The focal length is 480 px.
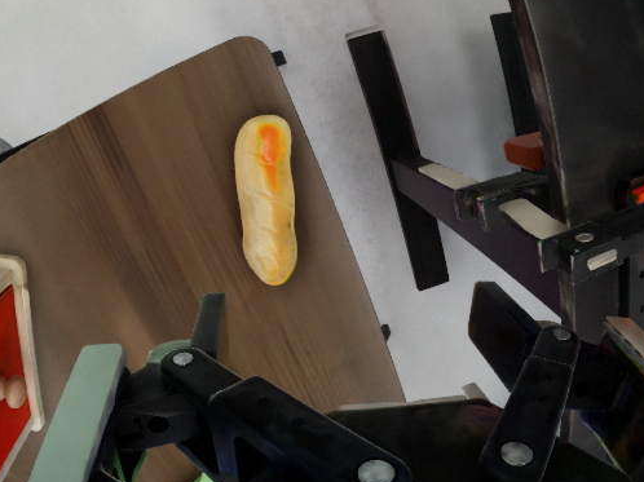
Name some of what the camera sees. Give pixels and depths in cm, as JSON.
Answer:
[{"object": "yellow bread roll toy", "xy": [255, 158], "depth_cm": 26.0}]

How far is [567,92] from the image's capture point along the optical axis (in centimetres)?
22.8

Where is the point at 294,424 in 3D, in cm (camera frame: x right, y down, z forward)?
(-0.5, 3.3, 8.3)

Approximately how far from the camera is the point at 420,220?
104.7 cm

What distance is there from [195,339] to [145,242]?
18.6cm

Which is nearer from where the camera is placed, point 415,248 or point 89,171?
point 89,171

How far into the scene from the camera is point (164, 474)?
0.35m

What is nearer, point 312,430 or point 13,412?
point 312,430

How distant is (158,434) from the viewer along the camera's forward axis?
4.06 inches

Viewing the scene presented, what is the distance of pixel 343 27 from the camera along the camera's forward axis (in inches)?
36.43

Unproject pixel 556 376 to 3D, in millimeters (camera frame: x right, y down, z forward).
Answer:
(52, 29, 94)

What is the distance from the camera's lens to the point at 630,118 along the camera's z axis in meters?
0.24

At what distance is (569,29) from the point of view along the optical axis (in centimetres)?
21.8

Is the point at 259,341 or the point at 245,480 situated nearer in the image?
the point at 245,480

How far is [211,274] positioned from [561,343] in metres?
0.23

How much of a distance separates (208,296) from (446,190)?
601mm

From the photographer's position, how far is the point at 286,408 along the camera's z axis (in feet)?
0.28

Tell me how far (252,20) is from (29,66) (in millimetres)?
491
